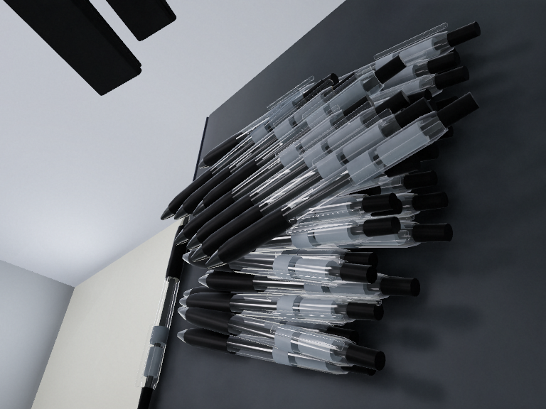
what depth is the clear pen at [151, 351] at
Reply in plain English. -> I'd say 0.264 m.
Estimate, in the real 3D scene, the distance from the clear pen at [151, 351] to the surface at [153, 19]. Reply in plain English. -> I'd say 0.192 m.
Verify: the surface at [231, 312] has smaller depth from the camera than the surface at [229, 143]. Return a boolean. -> True
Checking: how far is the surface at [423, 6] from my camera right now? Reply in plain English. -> About 0.247 m.
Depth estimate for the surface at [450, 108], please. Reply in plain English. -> 0.143 m.
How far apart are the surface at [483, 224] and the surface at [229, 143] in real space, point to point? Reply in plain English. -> Around 0.174 m, point to point.
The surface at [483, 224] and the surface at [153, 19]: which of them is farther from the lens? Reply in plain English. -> The surface at [153, 19], it's more distant.
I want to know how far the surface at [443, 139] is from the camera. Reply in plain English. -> I'd say 0.189 m.
